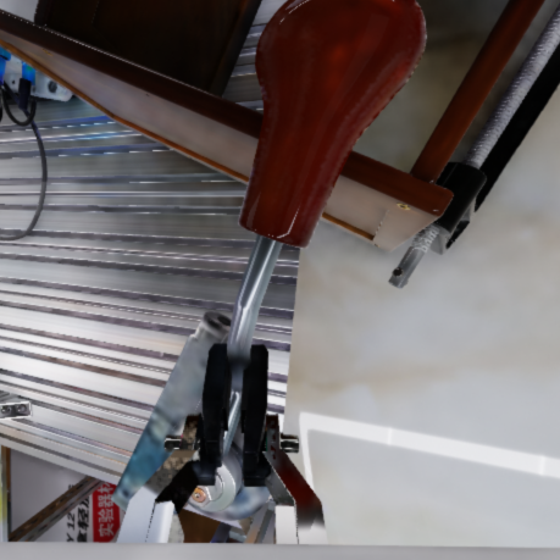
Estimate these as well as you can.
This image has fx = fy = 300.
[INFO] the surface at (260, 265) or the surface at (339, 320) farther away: the surface at (339, 320)
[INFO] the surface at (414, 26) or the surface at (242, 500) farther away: the surface at (242, 500)
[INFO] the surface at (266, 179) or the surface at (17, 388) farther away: the surface at (17, 388)
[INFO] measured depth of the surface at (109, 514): 94.6 centimeters
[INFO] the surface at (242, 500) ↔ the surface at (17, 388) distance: 52.7 centimeters
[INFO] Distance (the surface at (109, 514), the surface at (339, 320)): 119.6 centimeters
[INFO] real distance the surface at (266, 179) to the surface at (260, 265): 2.9 centimeters
